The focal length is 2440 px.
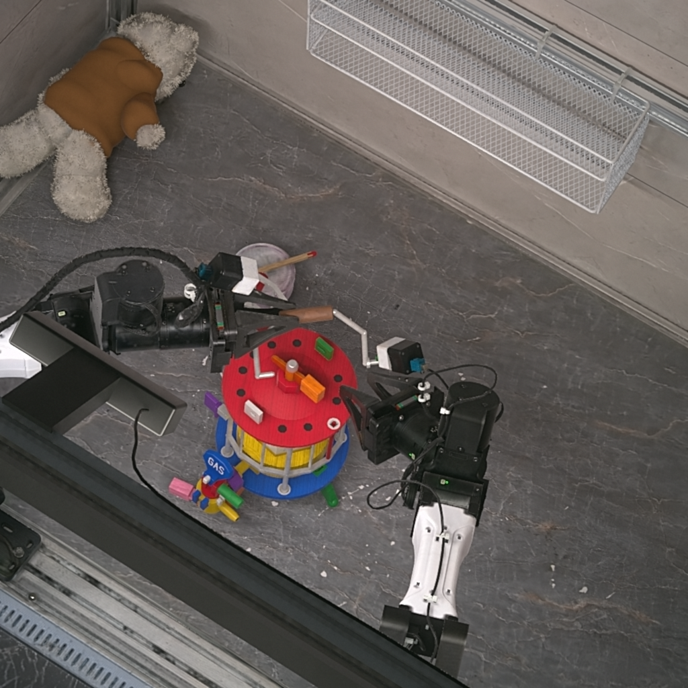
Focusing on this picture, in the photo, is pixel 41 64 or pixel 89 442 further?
pixel 41 64

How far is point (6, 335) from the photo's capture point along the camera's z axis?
265.1 cm

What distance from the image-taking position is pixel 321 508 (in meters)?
3.083

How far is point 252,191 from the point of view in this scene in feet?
10.866

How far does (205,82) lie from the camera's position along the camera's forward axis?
133.65 inches

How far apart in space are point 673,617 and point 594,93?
26.05 inches

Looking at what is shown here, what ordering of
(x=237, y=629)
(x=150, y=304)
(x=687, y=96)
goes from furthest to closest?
(x=687, y=96)
(x=150, y=304)
(x=237, y=629)

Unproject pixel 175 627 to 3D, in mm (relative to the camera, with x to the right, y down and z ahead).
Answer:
(-206, 348, 2987)

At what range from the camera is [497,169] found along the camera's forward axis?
3.260m

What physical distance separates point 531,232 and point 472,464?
67.4 centimetres

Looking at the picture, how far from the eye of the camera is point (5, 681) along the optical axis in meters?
2.929

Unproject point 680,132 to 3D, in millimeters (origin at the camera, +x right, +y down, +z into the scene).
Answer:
(403, -253, 2919)

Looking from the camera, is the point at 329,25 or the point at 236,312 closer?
the point at 236,312

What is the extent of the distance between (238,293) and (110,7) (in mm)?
878

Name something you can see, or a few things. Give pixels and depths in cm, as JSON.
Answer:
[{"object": "white wire basket", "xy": [633, 143], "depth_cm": 293.1}, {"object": "blue plate", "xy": [222, 466], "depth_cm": 292.4}, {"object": "white plush dog", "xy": [87, 123], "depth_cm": 325.1}, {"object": "orange wooden block", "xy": [318, 393], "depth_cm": 289.2}, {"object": "bucket handle", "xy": [314, 315], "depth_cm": 272.6}]

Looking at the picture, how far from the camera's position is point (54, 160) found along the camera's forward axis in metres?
3.310

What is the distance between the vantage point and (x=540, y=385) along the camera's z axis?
3201mm

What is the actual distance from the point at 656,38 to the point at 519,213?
1.581 ft
